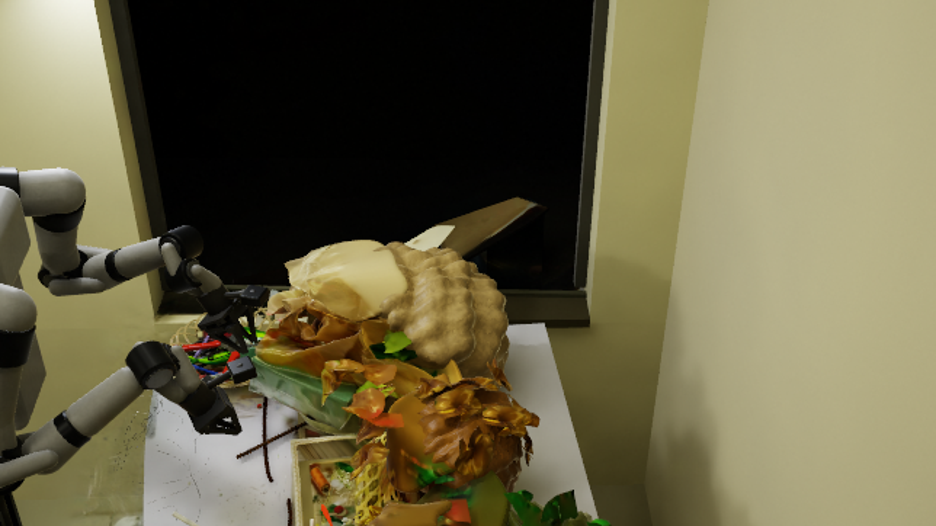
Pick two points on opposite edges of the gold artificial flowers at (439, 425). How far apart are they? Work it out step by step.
Actual span ≈ 33.5 cm
Opposite edges: (360, 426), (539, 424)
Apparent span = √((539 - 360)² + (426 - 424)²) = 179 px
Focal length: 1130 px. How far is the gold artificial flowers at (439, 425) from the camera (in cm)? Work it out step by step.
Depth = focal length · actual span / apparent span = 1130 · 33.5 / 179 = 211.5 cm
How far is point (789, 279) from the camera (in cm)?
186.6
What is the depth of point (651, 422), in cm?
311.6
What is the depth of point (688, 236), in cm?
264.4
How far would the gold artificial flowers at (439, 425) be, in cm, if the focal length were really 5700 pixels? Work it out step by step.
Depth = focal length · actual span / apparent span = 5700 · 33.5 / 179 = 1066.8 cm
